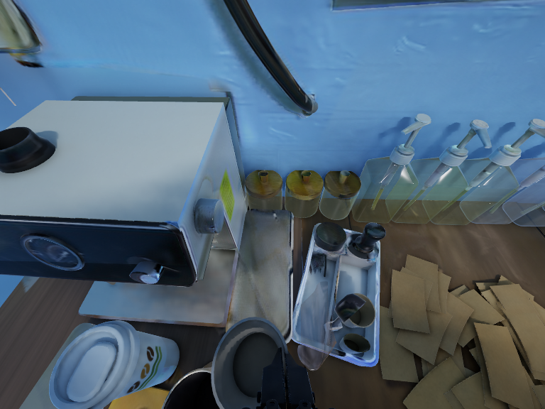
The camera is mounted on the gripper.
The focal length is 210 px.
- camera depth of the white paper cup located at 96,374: 231mm
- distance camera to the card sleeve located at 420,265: 475mm
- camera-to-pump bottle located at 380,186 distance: 436mm
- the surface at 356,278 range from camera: 461mm
